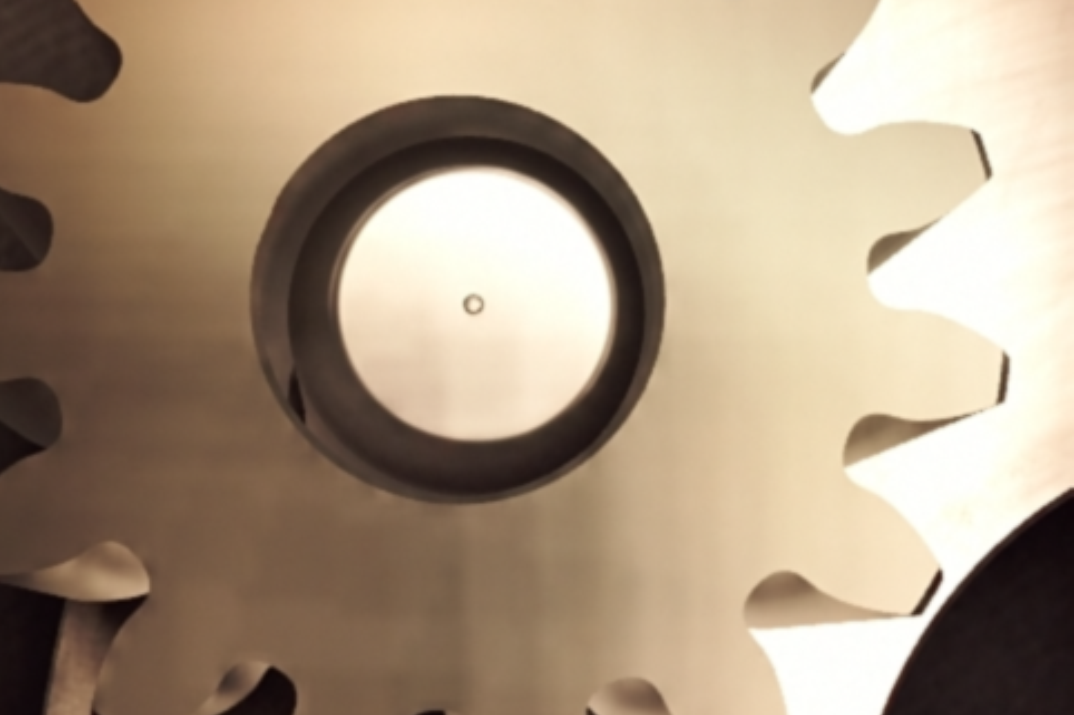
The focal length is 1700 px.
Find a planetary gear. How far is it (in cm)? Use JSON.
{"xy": [177, 241], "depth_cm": 6.5}
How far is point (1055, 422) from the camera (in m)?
0.09
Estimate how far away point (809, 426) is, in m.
0.06
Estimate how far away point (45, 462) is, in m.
0.06
